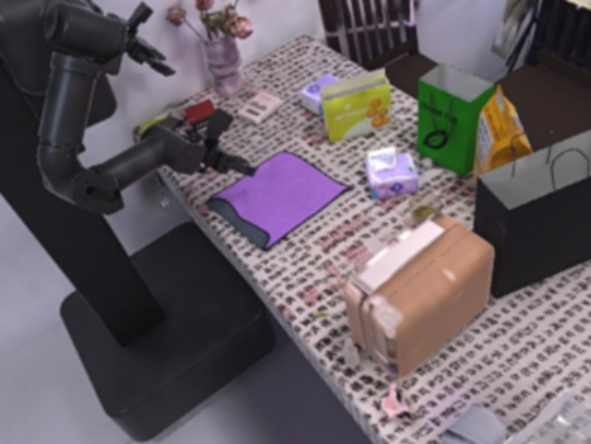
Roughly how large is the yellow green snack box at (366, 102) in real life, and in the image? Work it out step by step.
Physical span ≈ 20.3 cm
Opposite edges: (323, 115), (390, 96)
Span in the image = √((390 - 323)² + (115 - 96)²) = 70 px
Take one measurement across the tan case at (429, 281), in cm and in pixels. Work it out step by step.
Physical span ≈ 33.6 cm
Opposite edges: (358, 344), (479, 237)
Span in the image = √((479 - 358)² + (344 - 237)²) = 162 px
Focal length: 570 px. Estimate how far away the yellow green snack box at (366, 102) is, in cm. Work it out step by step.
Depth = focal length × physical span / span in the image = 570 × 20.3 / 70 = 165.3 cm
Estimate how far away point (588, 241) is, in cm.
122.5
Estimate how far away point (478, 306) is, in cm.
120.5
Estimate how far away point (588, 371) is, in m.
1.121
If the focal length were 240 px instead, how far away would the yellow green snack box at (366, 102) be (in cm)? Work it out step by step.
Depth = focal length × physical span / span in the image = 240 × 20.3 / 70 = 69.6 cm
